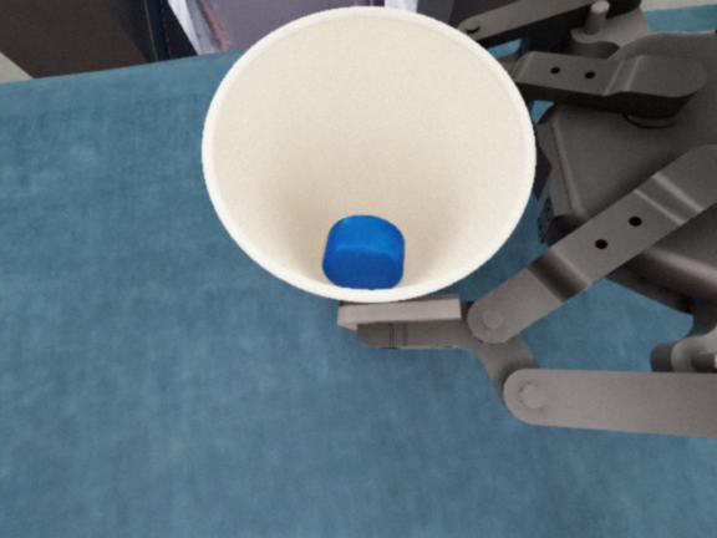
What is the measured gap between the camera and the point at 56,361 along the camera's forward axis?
0.18m

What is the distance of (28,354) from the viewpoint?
181 millimetres

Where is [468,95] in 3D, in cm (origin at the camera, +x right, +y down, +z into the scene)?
(3.2, -5.1, 8.6)

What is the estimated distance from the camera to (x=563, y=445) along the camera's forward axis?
16.6cm

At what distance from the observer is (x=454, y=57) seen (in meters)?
0.08

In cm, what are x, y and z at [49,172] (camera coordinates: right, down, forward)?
(-20.5, -6.5, 20.8)

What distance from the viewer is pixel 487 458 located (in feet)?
0.54

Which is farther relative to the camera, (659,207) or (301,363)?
(301,363)

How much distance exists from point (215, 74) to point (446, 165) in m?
0.21

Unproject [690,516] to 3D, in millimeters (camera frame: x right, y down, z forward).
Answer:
(181, 134, 157)

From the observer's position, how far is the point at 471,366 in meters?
0.18

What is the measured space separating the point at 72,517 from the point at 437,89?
263mm

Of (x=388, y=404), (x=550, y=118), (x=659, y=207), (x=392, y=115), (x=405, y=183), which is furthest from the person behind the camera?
(x=388, y=404)

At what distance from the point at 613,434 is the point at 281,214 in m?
0.22

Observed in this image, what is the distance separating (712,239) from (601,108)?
1.70 inches

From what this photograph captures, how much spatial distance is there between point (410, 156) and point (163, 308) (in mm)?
168

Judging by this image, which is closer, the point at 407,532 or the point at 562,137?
the point at 562,137

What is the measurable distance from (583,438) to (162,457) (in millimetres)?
235

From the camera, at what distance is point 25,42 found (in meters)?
0.34

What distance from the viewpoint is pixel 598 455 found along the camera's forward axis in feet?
0.54

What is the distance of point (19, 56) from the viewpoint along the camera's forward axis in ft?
1.14

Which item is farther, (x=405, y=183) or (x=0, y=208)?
(x=0, y=208)

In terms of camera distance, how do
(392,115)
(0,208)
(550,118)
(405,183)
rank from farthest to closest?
(0,208) → (405,183) → (392,115) → (550,118)
